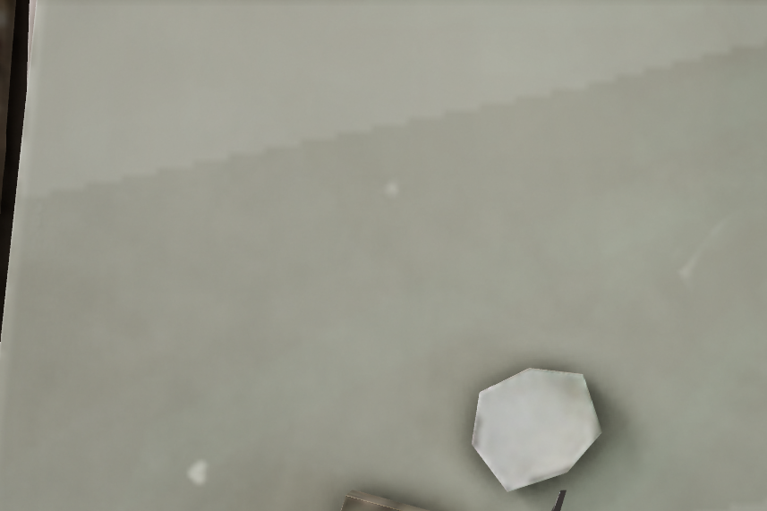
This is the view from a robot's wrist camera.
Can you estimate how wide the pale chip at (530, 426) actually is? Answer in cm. 2.4 cm
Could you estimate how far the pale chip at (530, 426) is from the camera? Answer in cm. 13.6 cm
